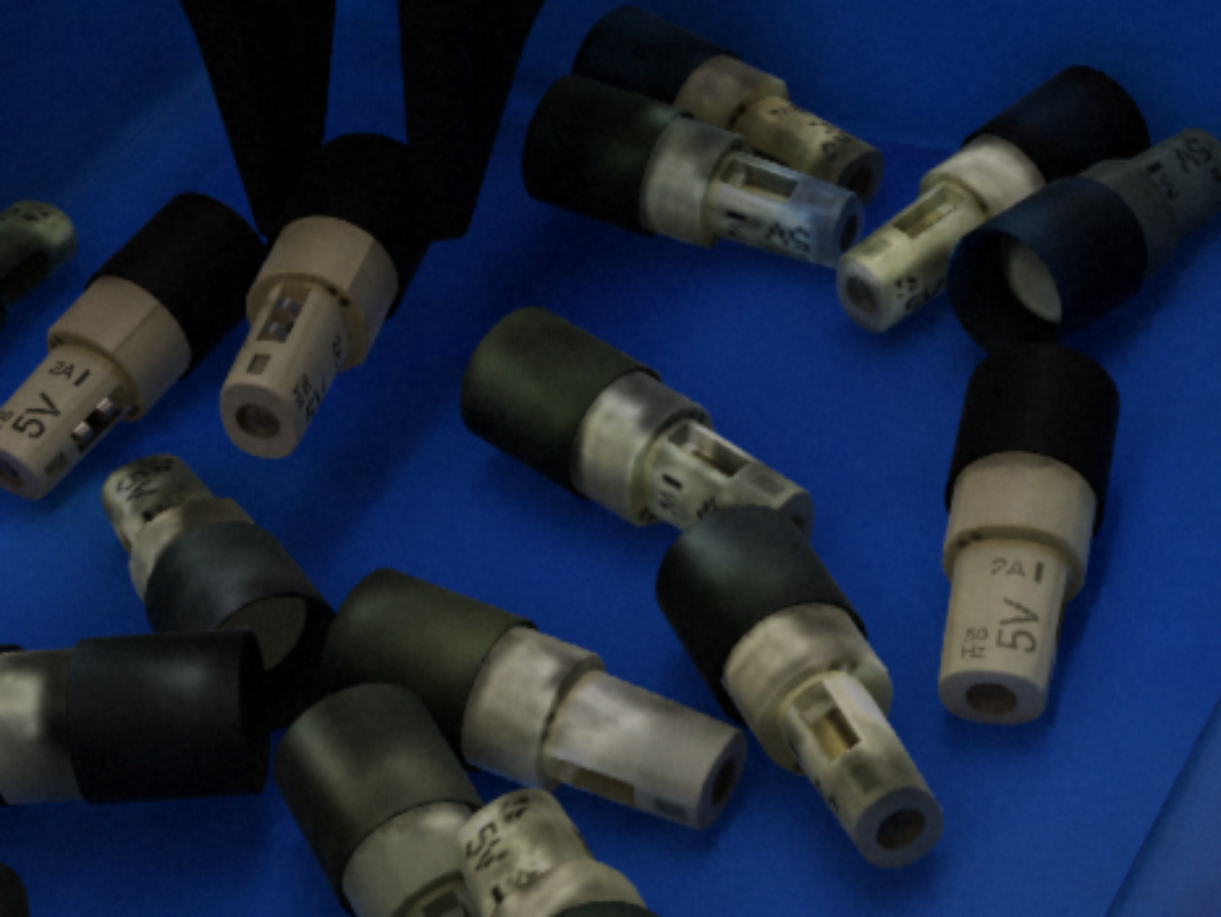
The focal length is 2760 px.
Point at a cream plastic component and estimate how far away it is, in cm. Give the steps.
Location: (323, 289)
Edge pixels: (246, 311), (355, 366)
Size in the image = √((355 - 246)² + (366 - 311)²) = 122 px
Actual size ≈ 1.8 cm
Depth = focal length × actual size / size in the image = 2760 × 1.8 / 122 = 40.7 cm
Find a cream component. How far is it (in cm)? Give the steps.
Location: (1010, 603)
Edge pixels: (991, 722), (1030, 453)
Size in the image = √((1030 - 991)² + (722 - 453)²) = 272 px
Actual size ≈ 3.9 cm
Depth = focal length × actual size / size in the image = 2760 × 3.9 / 272 = 39.6 cm
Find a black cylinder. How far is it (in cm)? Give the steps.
Location: (349, 192)
Edge pixels: (300, 183), (426, 249)
Size in the image = √((426 - 300)² + (249 - 183)²) = 142 px
Actual size ≈ 2.2 cm
Depth = focal length × actual size / size in the image = 2760 × 2.2 / 142 = 42.8 cm
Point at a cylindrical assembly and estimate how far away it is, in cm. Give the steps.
Location: (797, 632)
Edge pixels: (747, 728), (872, 649)
Size in the image = √((872 - 747)² + (728 - 649)²) = 148 px
Actual size ≈ 1.9 cm
Depth = focal length × actual size / size in the image = 2760 × 1.9 / 148 = 35.4 cm
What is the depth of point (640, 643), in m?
0.391
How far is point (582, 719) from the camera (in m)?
0.361
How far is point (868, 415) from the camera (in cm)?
42.4
